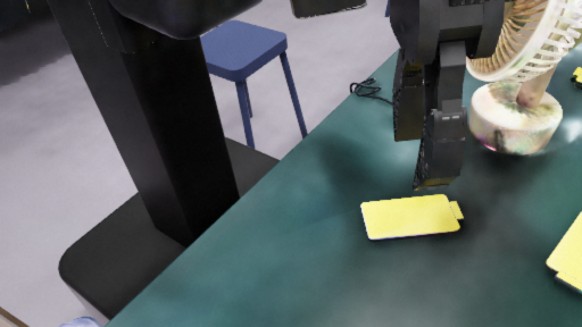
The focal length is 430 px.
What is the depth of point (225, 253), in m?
0.458
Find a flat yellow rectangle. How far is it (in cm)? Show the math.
Position in the image: (427, 215)
Opposite edges: (364, 221), (461, 211)
Size in the image = sqrt((461 - 364)**2 + (221 - 211)**2) = 98 px
True size ~ 10.3 cm
Depth = focal length * true size / size in the image = 430 * 10.3 / 98 = 45.2 cm
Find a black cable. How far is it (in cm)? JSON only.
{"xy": [364, 94], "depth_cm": 63.9}
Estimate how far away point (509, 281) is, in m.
0.407
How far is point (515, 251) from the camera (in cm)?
42.9
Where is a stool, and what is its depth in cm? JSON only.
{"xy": [234, 41], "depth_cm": 143.0}
